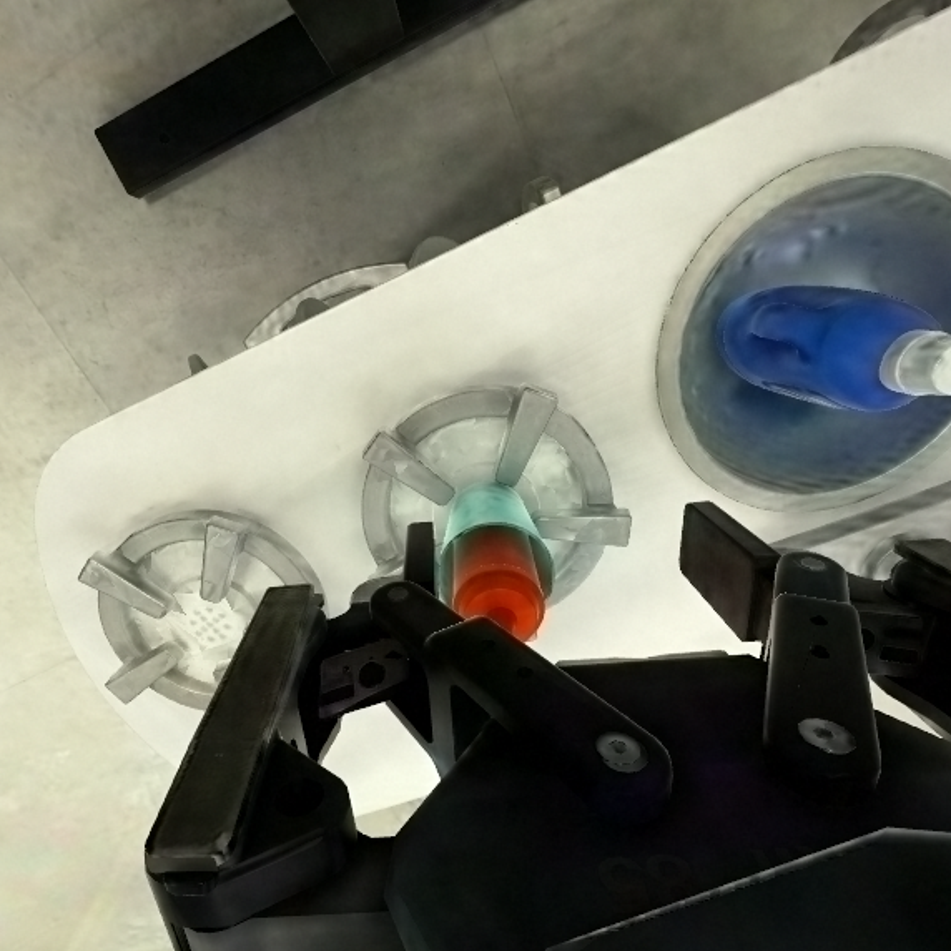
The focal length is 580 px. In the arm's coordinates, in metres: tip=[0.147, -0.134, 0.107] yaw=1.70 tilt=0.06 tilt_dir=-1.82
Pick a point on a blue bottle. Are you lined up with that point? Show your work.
Blue bottle: at (787, 359)
Spot straight below the gripper: (517, 440)
Gap right in the image ≈ 0.128 m
Gap up in the image ≈ 0.027 m
Image right, in the arm's axes = (cos(yaw), sin(yaw)) = (cos(1.70), sin(1.70)) = (-0.129, 0.992)
Image up, in the arm's axes = (-sin(yaw), cos(yaw)) = (-0.992, -0.129)
Move = gap right × image right + gap up × image up = 0.128 × (-0.129, 0.992) + 0.027 × (-0.992, -0.129) = (-0.043, 0.123) m
Goal = tip + move = (0.147, -0.134) + (-0.043, 0.123) = (0.104, -0.011) m
Distance to move = √((-0.043)² + 0.123²) = 0.130 m
Lined up (within 0.02 m)? 0.130 ≥ 0.02, so no
